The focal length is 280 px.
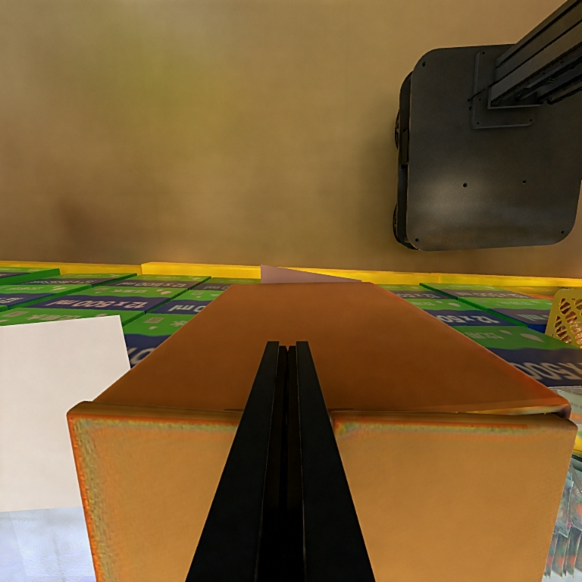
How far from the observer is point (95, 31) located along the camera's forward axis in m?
1.06

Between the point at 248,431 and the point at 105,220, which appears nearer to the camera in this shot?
the point at 248,431

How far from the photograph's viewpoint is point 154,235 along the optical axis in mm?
1214

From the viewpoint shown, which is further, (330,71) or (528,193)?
(330,71)

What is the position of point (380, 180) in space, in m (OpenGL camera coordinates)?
(0.378, 0.464, -1.168)

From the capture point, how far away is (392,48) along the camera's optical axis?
106.9cm

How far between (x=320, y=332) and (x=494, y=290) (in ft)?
3.72

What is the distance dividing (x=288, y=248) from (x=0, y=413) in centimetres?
99.7

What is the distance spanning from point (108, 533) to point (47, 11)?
5.599ft

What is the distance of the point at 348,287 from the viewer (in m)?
0.30

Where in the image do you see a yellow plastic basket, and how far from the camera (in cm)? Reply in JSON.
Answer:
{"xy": [550, 327], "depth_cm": 61.7}

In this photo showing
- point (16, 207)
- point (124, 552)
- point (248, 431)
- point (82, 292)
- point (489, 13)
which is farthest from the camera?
point (16, 207)

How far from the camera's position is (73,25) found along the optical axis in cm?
105.3

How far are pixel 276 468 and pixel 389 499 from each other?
0.08 metres

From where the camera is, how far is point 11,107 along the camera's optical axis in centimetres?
111.1

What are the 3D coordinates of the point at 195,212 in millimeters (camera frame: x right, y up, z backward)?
(-413, 338, -1195)

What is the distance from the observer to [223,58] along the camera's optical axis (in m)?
1.08

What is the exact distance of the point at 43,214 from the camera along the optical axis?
3.925 ft
